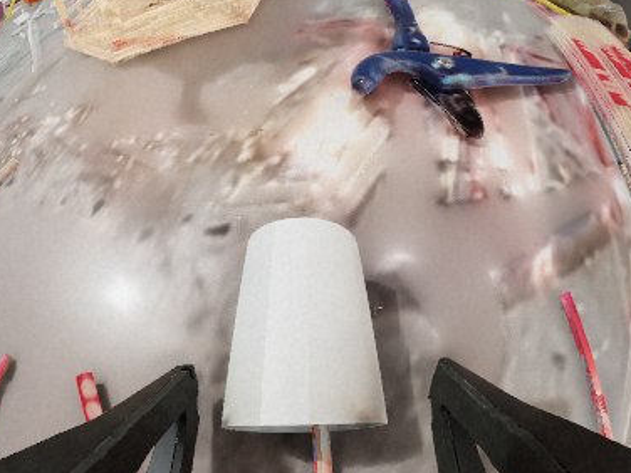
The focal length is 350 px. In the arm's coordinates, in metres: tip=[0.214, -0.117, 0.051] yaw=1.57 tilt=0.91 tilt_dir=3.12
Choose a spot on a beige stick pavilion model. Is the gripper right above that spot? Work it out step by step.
Beige stick pavilion model: pixel (109, 24)
Going straight down, the gripper lands at: (312, 386)
Gap right in the picture ~ -0.134 m
Gap up in the picture ~ 0.209 m
Picture right, in the arm's axes = (cos(yaw), sin(yaw)) = (cos(1.57), sin(1.57)) = (0.001, 1.000)
Picture up, in the arm's axes = (-sin(yaw), cos(yaw)) = (-1.000, 0.001)
Move = gap right * picture right + gap up * picture up = -0.134 * (0.001, 1.000) + 0.209 * (-1.000, 0.001) = (-0.209, -0.134) m
New position = tip + move = (0.214, -0.117) + (-0.209, -0.134) = (0.005, -0.251) m
Distance to move = sqrt((-0.209)**2 + (-0.134)**2) = 0.248 m
Lined up (within 0.02 m)? 0.248 >= 0.02, so no
